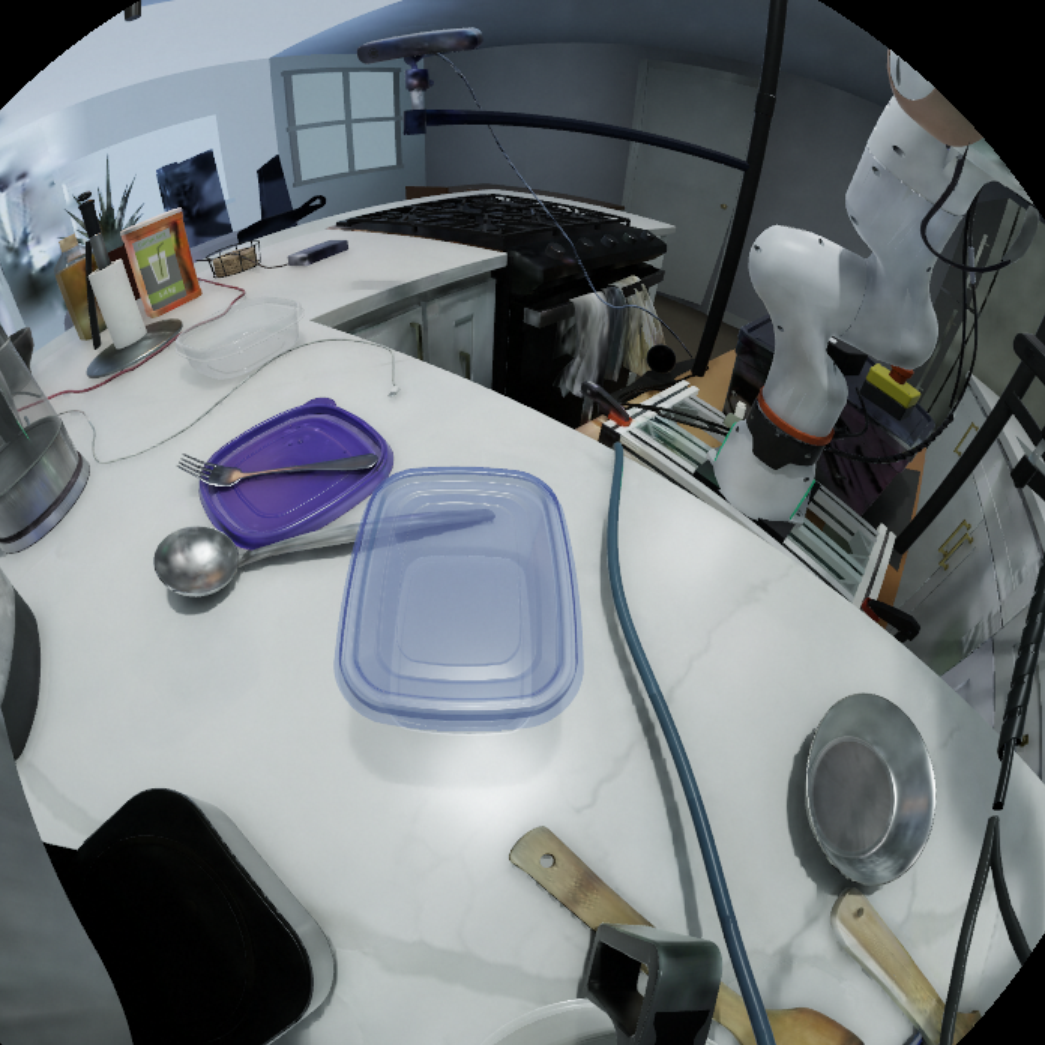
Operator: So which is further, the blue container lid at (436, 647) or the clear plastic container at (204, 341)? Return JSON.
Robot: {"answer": "clear plastic container"}
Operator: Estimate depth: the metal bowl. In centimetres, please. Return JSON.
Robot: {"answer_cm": 20.8}
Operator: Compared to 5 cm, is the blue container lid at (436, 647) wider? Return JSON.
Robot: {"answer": true}
